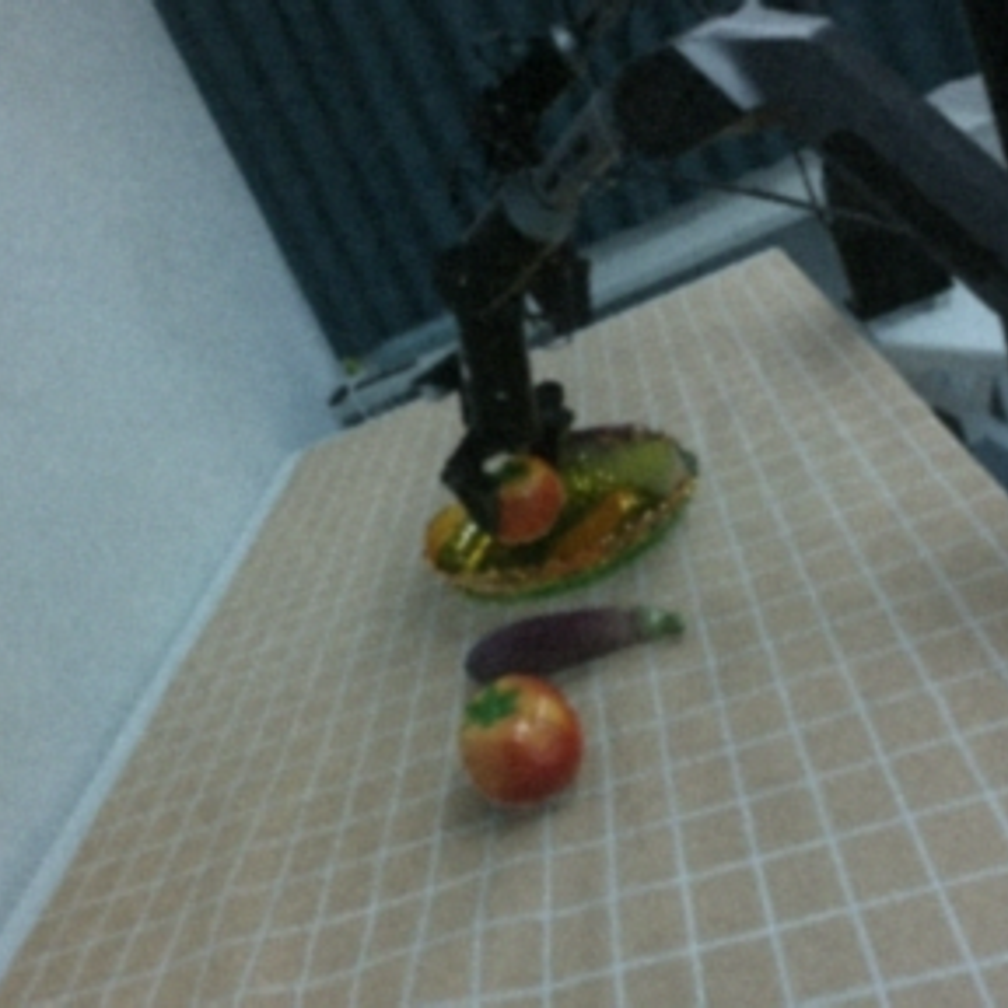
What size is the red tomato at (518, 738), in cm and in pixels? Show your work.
Real size ~ 7.8 cm
Endpoints: (492, 686), (549, 799)
Size in pixels = sqrt((549 - 492)**2 + (799 - 686)**2) = 127 px
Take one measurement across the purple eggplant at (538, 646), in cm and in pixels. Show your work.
Real size ~ 15.9 cm
Endpoints: (462, 666), (675, 613)
Size in pixels = sqrt((675 - 462)**2 + (666 - 613)**2) = 219 px
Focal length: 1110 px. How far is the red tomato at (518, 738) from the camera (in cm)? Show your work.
Distance from the camera = focal length * real size / size in pixels = 1110 * 7.8 / 127 = 68.2 cm
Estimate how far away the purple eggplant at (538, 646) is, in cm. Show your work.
Distance from the camera = focal length * real size / size in pixels = 1110 * 15.9 / 219 = 80.6 cm
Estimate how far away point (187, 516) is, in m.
1.41
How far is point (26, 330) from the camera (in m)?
1.22
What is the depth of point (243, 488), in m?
1.60
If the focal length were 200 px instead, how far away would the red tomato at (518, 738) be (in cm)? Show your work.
Distance from the camera = focal length * real size / size in pixels = 200 * 7.8 / 127 = 12.3 cm
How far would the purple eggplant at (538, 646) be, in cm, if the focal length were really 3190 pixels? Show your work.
Distance from the camera = focal length * real size / size in pixels = 3190 * 15.9 / 219 = 231.6 cm
